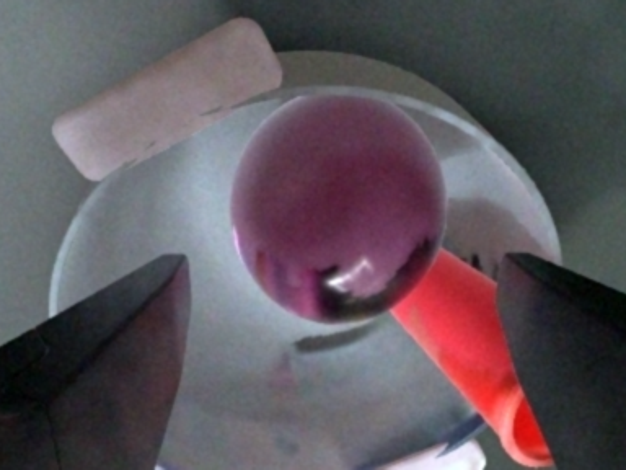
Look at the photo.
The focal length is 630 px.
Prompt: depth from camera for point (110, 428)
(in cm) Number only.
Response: 7.3

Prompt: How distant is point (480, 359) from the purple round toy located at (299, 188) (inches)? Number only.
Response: 2.1

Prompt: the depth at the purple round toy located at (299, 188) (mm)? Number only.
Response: 117

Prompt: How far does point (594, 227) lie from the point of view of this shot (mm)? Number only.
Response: 207

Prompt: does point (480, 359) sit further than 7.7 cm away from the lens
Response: Yes.

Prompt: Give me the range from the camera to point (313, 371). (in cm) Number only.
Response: 20.9

